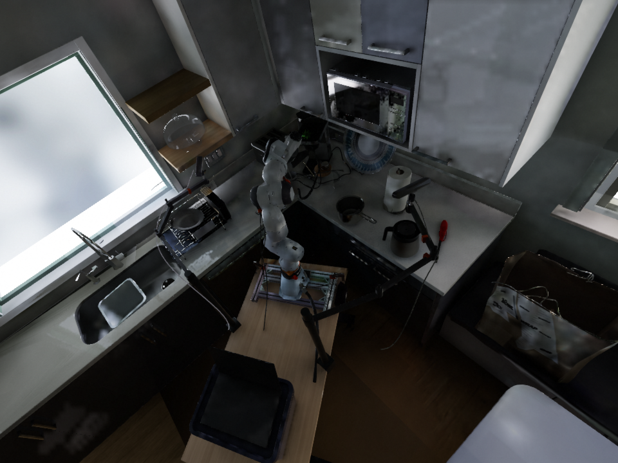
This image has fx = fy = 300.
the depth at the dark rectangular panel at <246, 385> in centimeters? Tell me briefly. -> Roughly 138 centimetres from the viewpoint.
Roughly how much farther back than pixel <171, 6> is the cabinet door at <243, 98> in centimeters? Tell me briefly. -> Something like 43 centimetres.
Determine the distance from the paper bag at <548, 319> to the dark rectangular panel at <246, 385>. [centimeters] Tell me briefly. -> Close to 134 centimetres.
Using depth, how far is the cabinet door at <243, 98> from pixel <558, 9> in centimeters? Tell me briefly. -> The distance is about 147 centimetres.
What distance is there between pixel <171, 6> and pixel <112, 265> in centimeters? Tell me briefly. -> 164 centimetres or so.
